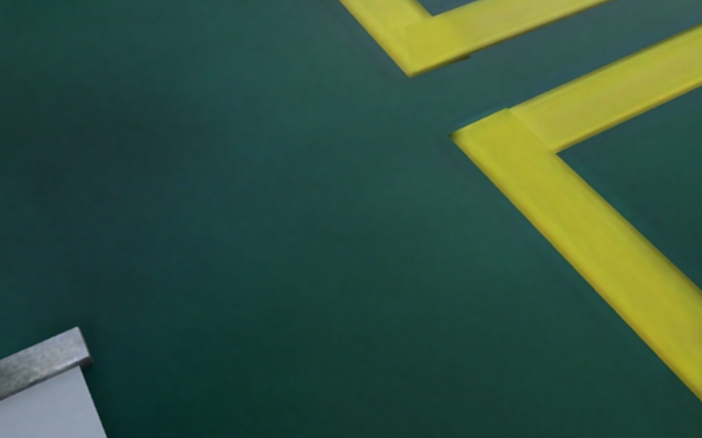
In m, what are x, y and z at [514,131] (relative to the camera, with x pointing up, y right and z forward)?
(0.025, 0.047, 0.246)

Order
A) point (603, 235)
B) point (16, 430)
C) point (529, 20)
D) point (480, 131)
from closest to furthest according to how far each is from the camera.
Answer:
point (16, 430) → point (603, 235) → point (480, 131) → point (529, 20)

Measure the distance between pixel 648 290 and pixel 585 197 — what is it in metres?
0.03

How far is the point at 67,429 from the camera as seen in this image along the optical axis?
0.620 ft

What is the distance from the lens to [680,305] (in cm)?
20.7

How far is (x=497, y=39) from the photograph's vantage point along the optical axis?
10.72 inches

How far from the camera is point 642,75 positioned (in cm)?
25.9

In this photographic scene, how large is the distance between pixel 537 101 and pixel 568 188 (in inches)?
1.36

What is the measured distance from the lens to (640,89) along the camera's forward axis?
0.26 meters

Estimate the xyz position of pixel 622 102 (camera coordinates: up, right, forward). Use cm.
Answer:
(3.4, 7.9, 25.2)

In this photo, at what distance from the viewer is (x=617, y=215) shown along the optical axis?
8.86 inches

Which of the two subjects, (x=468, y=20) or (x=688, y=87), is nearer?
(x=688, y=87)

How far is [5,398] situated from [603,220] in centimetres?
15.2

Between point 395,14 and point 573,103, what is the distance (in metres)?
0.07

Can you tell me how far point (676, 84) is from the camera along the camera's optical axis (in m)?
0.26

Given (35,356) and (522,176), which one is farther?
(522,176)

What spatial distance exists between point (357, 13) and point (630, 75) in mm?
88

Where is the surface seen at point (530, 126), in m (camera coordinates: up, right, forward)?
(0.026, 0.051, 0.247)

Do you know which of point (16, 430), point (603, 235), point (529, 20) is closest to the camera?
point (16, 430)

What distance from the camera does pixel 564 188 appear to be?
232mm

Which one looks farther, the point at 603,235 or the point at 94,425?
the point at 603,235

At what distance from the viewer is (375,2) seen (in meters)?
0.29

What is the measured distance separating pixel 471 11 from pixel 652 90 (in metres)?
0.06
